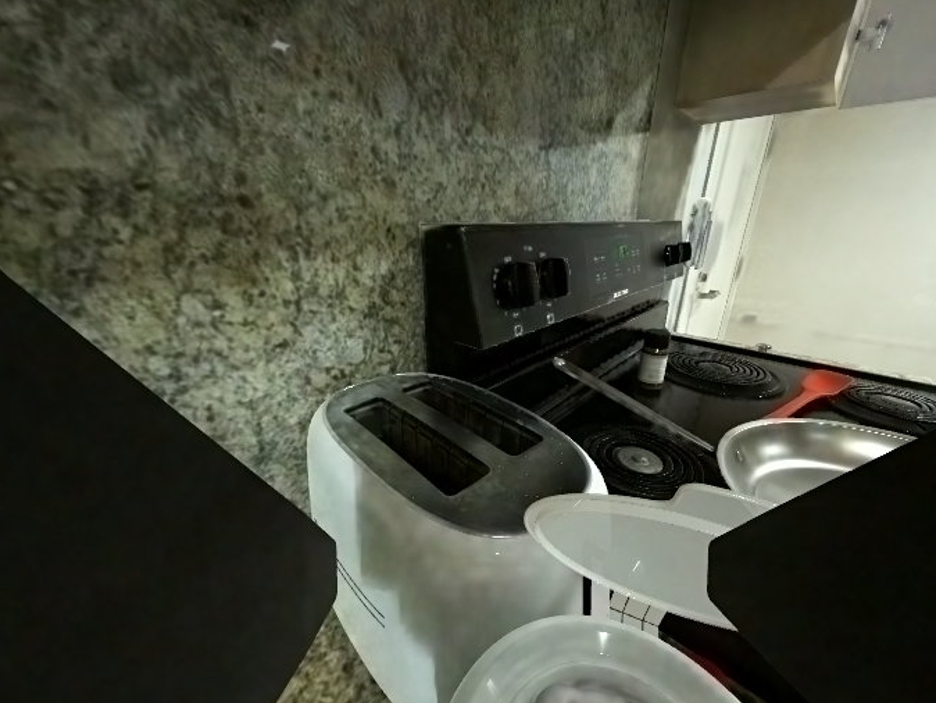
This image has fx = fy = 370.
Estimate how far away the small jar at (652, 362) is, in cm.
67.7
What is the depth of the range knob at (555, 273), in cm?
46.0
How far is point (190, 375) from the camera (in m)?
0.294
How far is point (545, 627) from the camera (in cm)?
13.3
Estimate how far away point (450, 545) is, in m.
0.197
